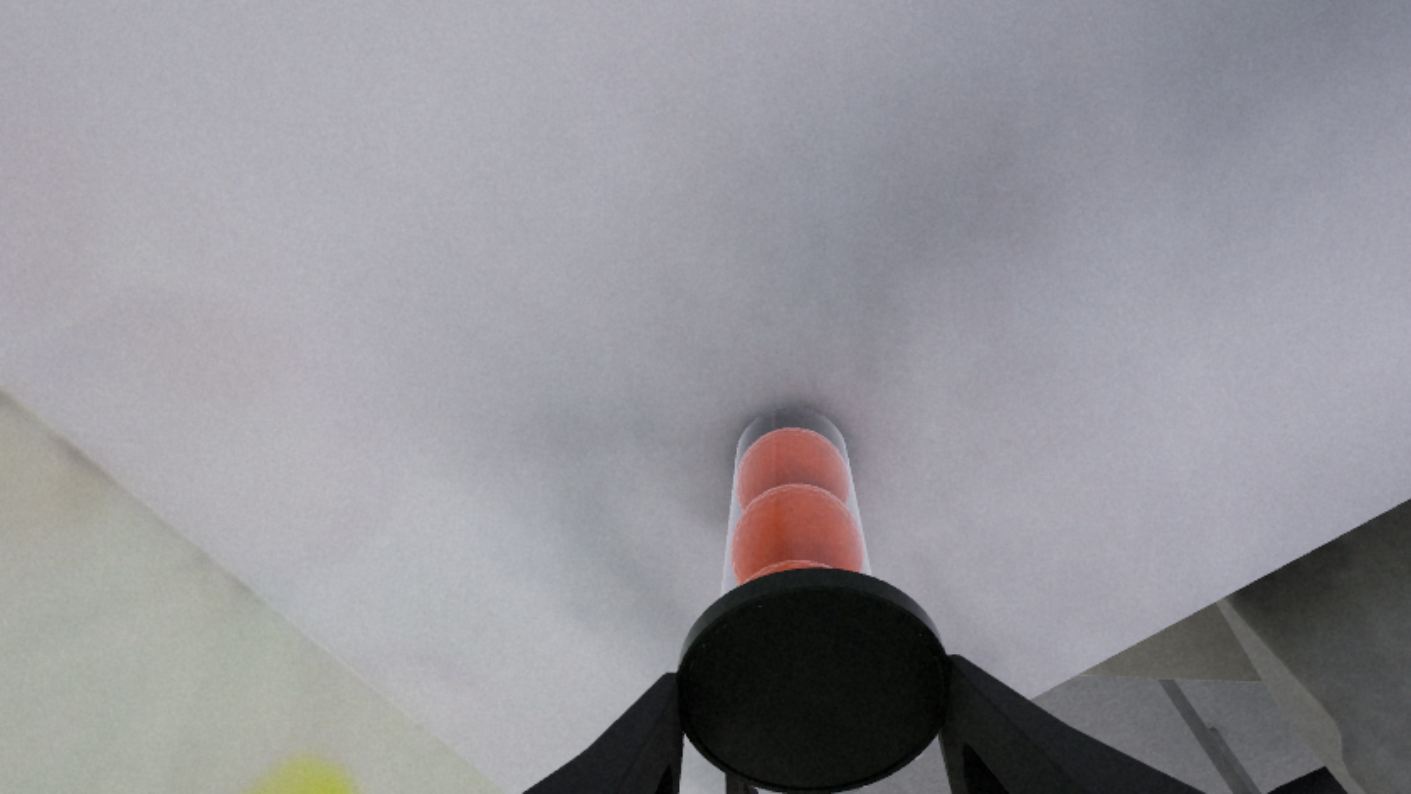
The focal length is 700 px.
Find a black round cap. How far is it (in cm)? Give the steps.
Position in the image: (870, 666)
Edges: (676, 681), (949, 681)
Size in the image = 949 − 676 = 273 px
Actual size ≈ 4.6 cm
Distance = focal length × actual size ÷ size in the image = 700 × 4.6 ÷ 273 = 11.8 cm
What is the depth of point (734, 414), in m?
0.279
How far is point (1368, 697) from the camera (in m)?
0.283
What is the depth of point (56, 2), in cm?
22.2
